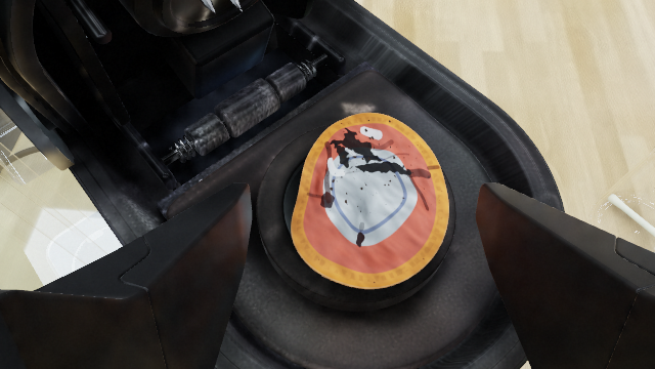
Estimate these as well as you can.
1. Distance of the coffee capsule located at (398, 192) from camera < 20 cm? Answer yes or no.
Yes.
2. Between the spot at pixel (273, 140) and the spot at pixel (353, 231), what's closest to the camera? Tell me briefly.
The spot at pixel (353, 231).
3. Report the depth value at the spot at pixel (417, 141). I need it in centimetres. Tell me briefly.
13.4 cm or so.
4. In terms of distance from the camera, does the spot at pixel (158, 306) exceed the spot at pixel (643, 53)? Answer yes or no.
No.
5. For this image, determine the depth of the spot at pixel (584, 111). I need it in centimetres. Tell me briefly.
48.8 cm, roughly.
